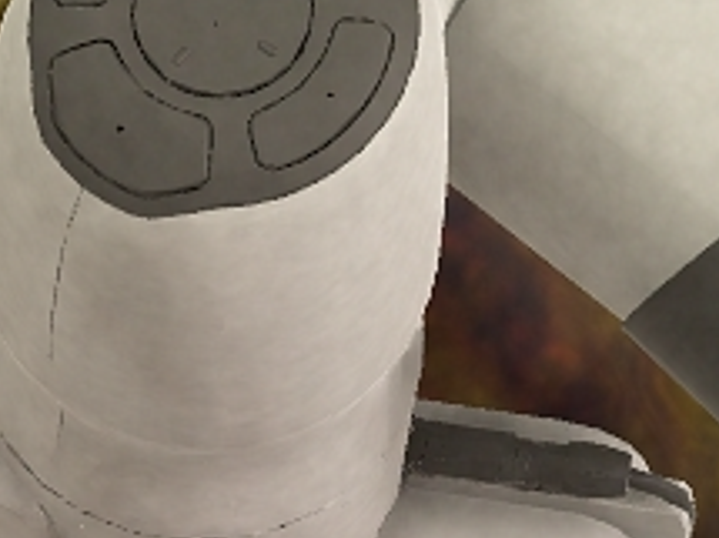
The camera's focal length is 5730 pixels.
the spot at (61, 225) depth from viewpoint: 1009 millimeters
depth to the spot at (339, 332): 1032 millimeters
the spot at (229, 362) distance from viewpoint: 1027 millimeters
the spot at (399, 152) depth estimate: 1002 millimeters
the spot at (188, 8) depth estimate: 1001 millimeters
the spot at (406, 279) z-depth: 1039 millimeters
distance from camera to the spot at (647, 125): 1045 millimeters
